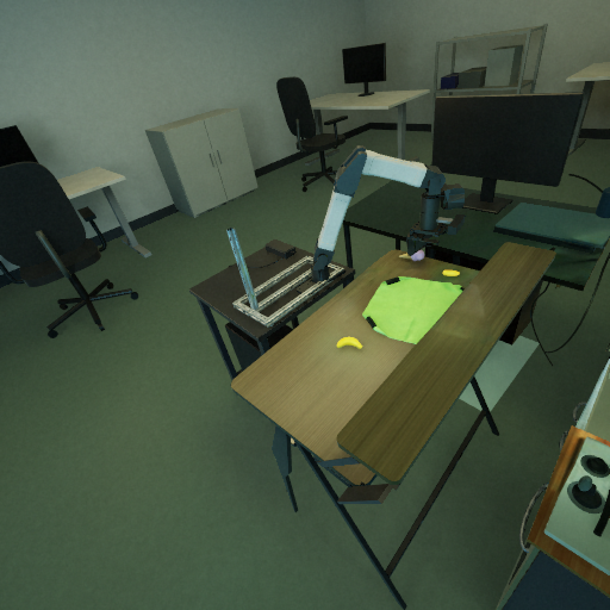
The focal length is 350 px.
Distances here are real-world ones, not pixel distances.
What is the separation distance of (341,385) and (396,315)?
0.29 metres

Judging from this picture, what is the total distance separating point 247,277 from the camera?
43.79 inches

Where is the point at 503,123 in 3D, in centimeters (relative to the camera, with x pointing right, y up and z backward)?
(80.7, 73.9, -142.7)

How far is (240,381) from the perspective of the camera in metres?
0.92

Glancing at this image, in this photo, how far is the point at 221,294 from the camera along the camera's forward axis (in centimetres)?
133.0

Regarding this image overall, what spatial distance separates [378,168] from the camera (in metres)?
1.01

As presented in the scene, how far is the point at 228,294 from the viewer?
1.32 m

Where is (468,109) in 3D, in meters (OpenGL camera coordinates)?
(0.697, 0.833, -1.493)

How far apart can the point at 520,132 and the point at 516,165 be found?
0.12 m

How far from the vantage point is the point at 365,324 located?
3.321 ft

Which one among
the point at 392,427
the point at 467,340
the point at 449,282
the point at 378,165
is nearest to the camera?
the point at 392,427

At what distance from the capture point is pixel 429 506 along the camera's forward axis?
114.8 cm

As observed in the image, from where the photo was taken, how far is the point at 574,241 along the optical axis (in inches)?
49.94

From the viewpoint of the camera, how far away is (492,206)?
1616 millimetres

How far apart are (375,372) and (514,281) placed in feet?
1.33

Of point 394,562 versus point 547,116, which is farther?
point 547,116

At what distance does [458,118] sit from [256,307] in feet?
4.04

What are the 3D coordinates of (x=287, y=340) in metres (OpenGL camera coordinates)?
(-0.050, -0.101, -1.013)

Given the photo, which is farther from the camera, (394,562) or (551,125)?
(551,125)

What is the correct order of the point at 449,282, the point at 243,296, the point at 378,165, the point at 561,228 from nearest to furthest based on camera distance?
the point at 378,165, the point at 449,282, the point at 243,296, the point at 561,228

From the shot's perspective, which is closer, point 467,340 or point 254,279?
point 467,340

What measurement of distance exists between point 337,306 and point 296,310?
15.7cm

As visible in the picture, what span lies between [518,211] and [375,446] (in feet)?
4.51
